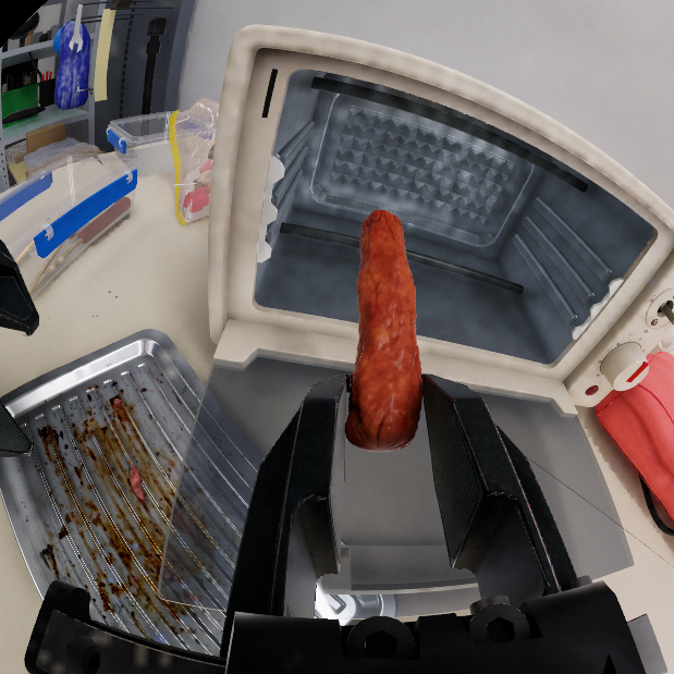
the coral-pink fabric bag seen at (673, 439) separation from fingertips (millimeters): 259
